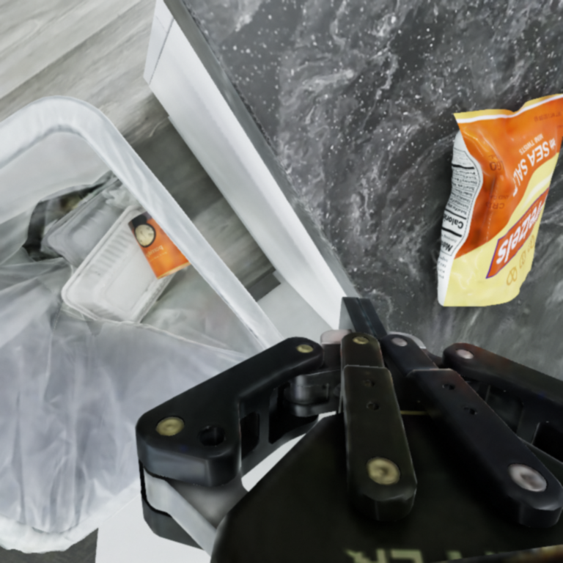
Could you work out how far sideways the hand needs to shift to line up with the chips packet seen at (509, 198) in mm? 103 right
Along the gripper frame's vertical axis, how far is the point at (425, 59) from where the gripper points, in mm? 119 up
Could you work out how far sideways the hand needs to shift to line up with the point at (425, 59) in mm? 52 right
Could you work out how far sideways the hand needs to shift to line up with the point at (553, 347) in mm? 226 right
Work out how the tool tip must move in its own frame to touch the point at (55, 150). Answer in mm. 266 left, then 64 up, then 264 forward
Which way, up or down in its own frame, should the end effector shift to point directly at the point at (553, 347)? down
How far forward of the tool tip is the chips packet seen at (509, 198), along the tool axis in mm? 82
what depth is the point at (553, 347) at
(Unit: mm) 374
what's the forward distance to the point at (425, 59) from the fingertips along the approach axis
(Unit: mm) 107
